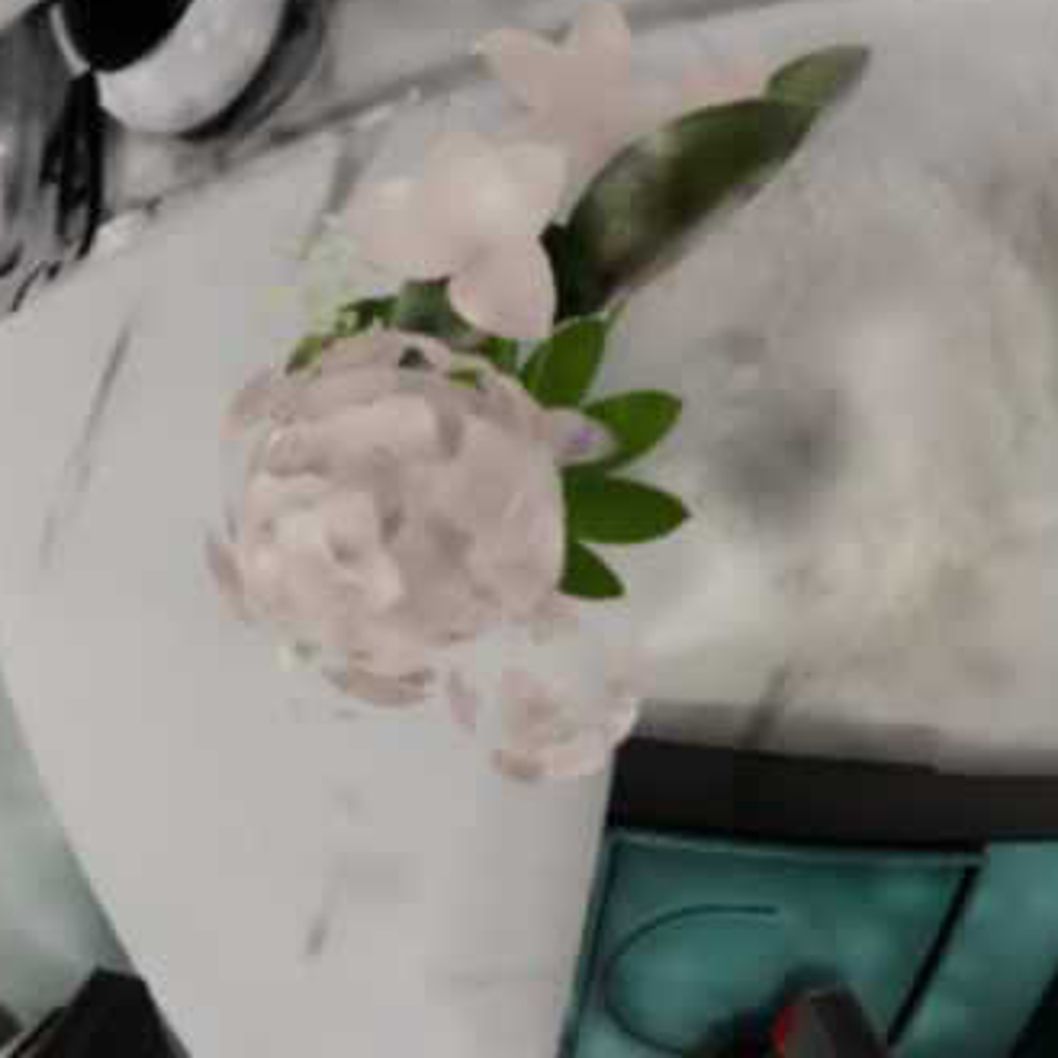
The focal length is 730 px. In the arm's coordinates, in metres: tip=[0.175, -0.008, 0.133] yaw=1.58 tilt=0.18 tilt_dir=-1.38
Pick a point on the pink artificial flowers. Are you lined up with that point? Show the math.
Pink artificial flowers: pixel (361, 500)
Spot straight below the gripper: (598, 622)
Offset right in the image ≈ -0.021 m
Offset up in the image ≈ 0.069 m
Image right, in the arm's axes = (cos(yaw), sin(yaw)) = (cos(1.58), sin(1.58)) = (-0.009, 1.000)
Image up, in the arm's axes = (-sin(yaw), cos(yaw)) = (-1.000, -0.009)
Move = offset right · image right + offset up · image up = -0.021 · (-0.009, 1.000) + 0.069 · (-1.000, -0.009) = (-0.069, -0.022) m
New position = tip + move = (0.175, -0.008) + (-0.069, -0.022) = (0.106, -0.030) m
Distance to move = √((-0.069)² + (-0.022)²) = 0.072 m
Lined up (within 0.02 m)? 0.072 ≥ 0.02, so no
